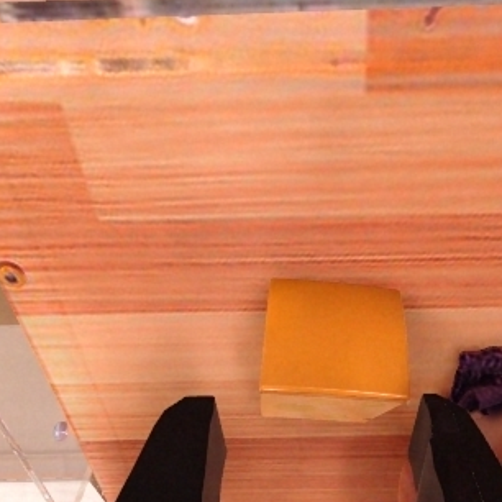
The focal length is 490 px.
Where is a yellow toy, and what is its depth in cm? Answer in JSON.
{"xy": [315, 328], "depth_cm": 13.0}
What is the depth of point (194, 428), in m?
0.108
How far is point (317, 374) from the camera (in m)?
0.123
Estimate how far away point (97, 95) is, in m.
0.113
